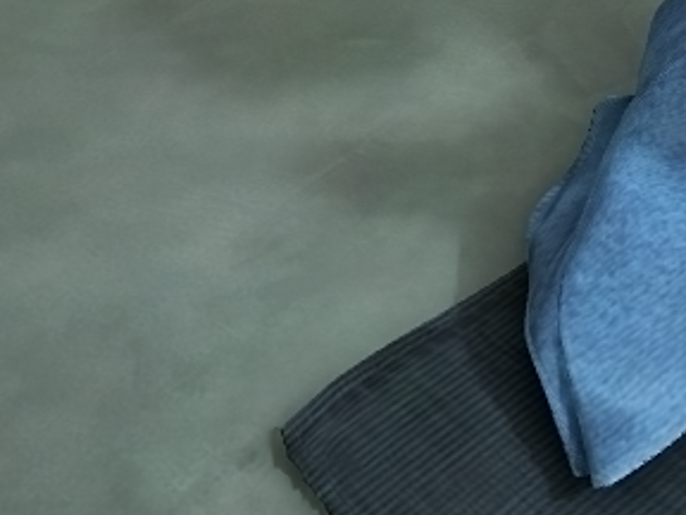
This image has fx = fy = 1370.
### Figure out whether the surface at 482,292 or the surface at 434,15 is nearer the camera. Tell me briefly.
Looks like the surface at 482,292.

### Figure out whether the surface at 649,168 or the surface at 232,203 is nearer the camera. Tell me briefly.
Looks like the surface at 649,168.

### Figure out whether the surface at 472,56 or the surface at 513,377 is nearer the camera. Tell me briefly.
Looks like the surface at 513,377.

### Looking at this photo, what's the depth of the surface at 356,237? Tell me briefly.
Estimated at 449 mm.

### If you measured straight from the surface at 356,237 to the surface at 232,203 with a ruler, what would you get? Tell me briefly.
It's about 49 mm.

